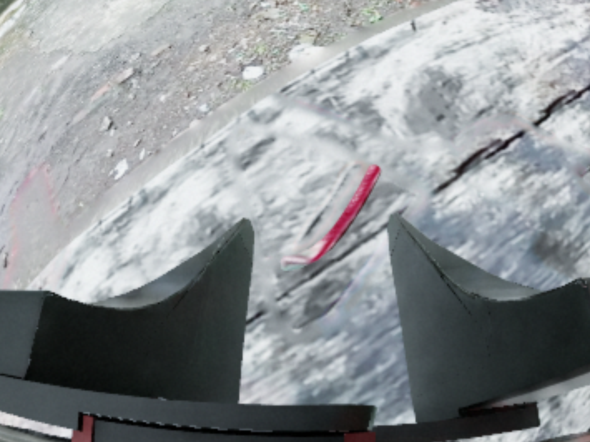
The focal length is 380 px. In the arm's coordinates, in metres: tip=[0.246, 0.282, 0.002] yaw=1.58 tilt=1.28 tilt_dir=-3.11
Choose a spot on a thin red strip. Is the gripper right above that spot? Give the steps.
Thin red strip: pixel (323, 246)
Where the gripper would land: (332, 257)
Offset right in the picture ≈ -0.005 m
Offset up in the picture ≈ 0.005 m
Picture right, in the arm's axes = (cos(yaw), sin(yaw)) = (cos(1.58), sin(1.58)) = (-0.009, 1.000)
Picture up, in the arm's axes = (-sin(yaw), cos(yaw)) = (-1.000, -0.009)
Move = offset right × picture right + offset up × picture up = -0.005 × (-0.009, 1.000) + 0.005 × (-1.000, -0.009) = (-0.005, -0.005) m
New position = tip + move = (0.246, 0.282) + (-0.005, -0.005) = (0.241, 0.277) m
Distance to move = √((-0.005)² + (-0.005)²) = 0.007 m
Lined up (within 0.02 m)? 0.007 < 0.02, so yes
